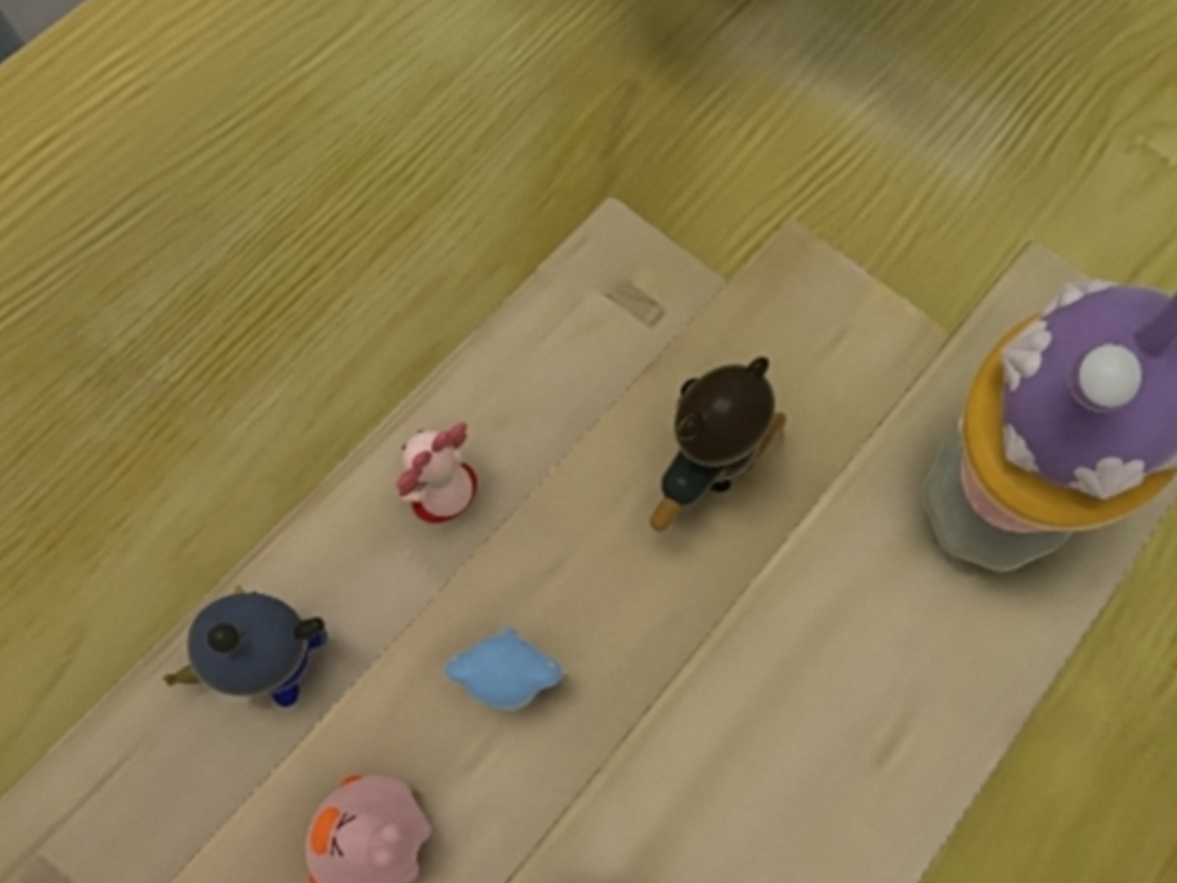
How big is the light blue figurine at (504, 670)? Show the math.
True span ~ 1.8 cm
Edges: (473, 646), (534, 694)
Span in the image = sqrt((534 - 473)**2 + (694 - 646)**2) = 78 px
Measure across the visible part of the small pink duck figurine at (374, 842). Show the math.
True span ~ 2.5 cm
Edges: (310, 822), (416, 856)
Span in the image = sqrt((416 - 310)**2 + (856 - 822)**2) = 111 px
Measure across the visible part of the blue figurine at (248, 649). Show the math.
True span ~ 2.7 cm
Edges: (228, 694), (272, 598)
Span in the image = sqrt((272 - 228)**2 + (694 - 598)**2) = 106 px
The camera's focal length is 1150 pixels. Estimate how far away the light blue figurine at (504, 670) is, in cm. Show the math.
Distance = focal length * true span / span in the image = 1150 * 1.8 / 78 = 26.5 cm
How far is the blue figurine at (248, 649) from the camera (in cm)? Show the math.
Distance = focal length * true span / span in the image = 1150 * 2.7 / 106 = 29.3 cm
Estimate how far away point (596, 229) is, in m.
0.395
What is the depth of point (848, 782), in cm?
22.4
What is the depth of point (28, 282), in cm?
41.9
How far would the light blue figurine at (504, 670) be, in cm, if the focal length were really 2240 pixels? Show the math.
Distance = focal length * true span / span in the image = 2240 * 1.8 / 78 = 51.7 cm
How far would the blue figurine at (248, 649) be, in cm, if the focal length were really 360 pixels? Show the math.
Distance = focal length * true span / span in the image = 360 * 2.7 / 106 = 9.2 cm
